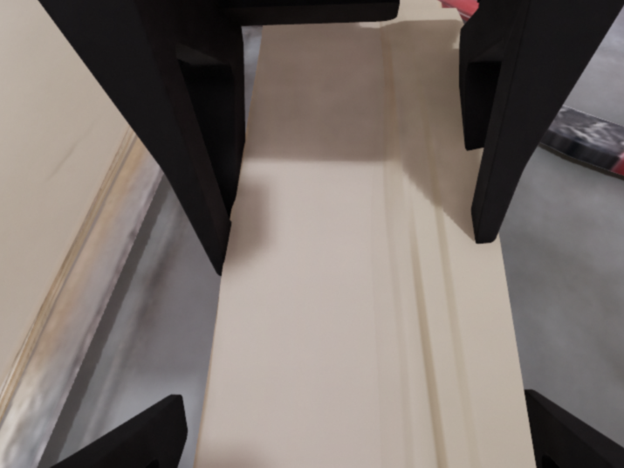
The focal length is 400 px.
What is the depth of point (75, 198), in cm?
24.7
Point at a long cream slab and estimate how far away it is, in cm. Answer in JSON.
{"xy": [31, 337], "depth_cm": 21.2}
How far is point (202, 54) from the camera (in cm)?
10.4
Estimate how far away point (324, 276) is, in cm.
10.6
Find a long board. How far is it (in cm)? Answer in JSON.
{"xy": [131, 188], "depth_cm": 26.3}
